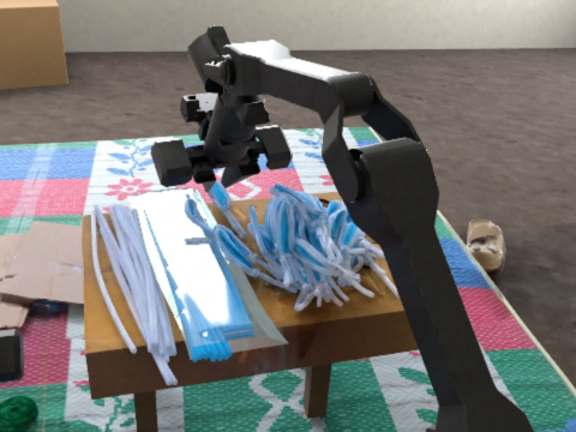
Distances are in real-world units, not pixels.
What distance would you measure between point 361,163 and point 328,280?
25.6 cm

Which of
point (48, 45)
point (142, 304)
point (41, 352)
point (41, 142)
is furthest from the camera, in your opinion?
point (48, 45)

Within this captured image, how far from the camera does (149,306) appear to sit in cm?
73.8

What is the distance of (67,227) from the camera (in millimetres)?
1353

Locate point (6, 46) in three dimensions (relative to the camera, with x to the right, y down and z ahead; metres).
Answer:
(-1.098, -0.663, 2.589)

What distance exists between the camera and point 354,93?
1.953 ft

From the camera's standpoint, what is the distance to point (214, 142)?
84.4 centimetres

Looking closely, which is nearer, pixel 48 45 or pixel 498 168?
pixel 498 168

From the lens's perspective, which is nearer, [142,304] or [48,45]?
[142,304]

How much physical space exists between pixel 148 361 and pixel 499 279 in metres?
1.198

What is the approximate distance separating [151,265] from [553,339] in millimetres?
1048

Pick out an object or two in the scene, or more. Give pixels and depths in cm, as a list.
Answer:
- dark green disc (15, 417): 92.9 cm

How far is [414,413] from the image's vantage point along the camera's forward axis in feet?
3.191

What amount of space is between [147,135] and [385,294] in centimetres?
171.6

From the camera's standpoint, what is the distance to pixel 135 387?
0.728 metres

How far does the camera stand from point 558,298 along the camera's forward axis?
1629 mm

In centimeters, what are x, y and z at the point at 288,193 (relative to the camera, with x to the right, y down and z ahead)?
(0.1, -2.9, 85.5)

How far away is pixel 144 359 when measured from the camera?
2.335 ft
